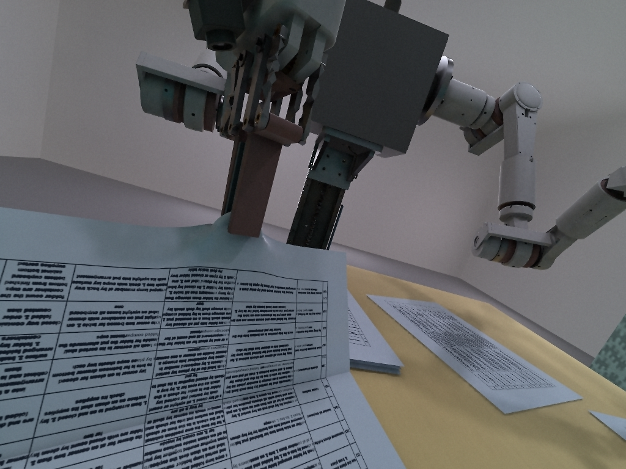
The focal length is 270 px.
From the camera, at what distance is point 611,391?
471 mm

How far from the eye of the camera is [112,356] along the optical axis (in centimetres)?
14.5

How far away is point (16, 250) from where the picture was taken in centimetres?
13.0

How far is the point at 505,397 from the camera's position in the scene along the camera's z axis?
342 mm

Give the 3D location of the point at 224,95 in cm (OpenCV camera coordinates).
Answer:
(-12.6, -19.8, 39.0)

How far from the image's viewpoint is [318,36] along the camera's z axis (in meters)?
0.152

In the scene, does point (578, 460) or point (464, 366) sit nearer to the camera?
point (578, 460)

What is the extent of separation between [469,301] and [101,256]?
0.856m

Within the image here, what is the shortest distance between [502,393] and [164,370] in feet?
1.312

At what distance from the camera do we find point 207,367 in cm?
17.2

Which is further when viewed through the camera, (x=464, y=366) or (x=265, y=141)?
(x=464, y=366)

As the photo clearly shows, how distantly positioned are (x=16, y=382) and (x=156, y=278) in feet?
0.227

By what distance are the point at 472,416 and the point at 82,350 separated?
13.86 inches

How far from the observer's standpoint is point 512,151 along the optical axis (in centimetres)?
63.0

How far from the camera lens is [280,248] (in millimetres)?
219

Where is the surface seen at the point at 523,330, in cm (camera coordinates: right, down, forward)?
(50.8, 23.2, 66.2)

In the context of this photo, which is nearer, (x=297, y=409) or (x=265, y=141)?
(x=265, y=141)
